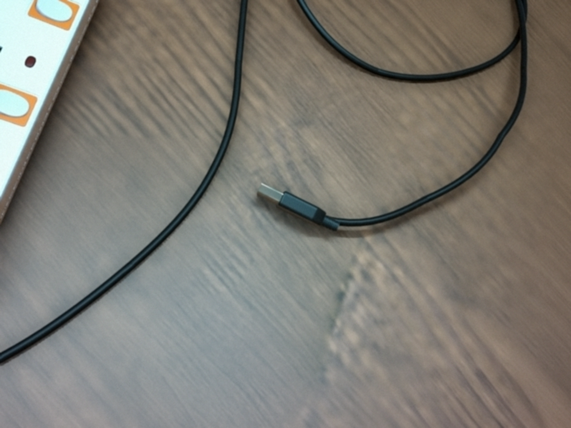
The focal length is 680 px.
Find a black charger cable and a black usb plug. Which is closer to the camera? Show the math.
Black charger cable: pixel (476, 169), depth ≈ 36.8 cm
Black usb plug: pixel (289, 203), depth ≈ 32.8 cm
Depths: 32.8 < 36.8
Answer: black usb plug
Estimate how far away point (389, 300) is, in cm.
34.5
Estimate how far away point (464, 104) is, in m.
0.41
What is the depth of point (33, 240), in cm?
29.7
